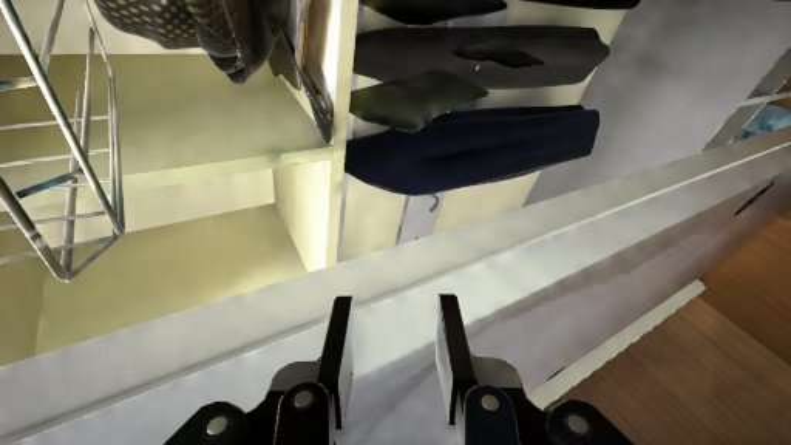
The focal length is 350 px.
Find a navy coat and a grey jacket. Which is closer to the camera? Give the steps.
Navy coat: pixel (526, 139), depth ~ 86.2 cm
Grey jacket: pixel (420, 68), depth ~ 65.0 cm
Compare the depths: 65.0 < 86.2
Closer to the camera: grey jacket
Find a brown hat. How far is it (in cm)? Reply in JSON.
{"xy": [247, 16], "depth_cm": 31.8}
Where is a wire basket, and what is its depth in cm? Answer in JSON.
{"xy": [44, 251], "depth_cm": 17.9}
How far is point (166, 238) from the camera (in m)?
0.680
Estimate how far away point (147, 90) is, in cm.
43.6
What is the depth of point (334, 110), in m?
0.383
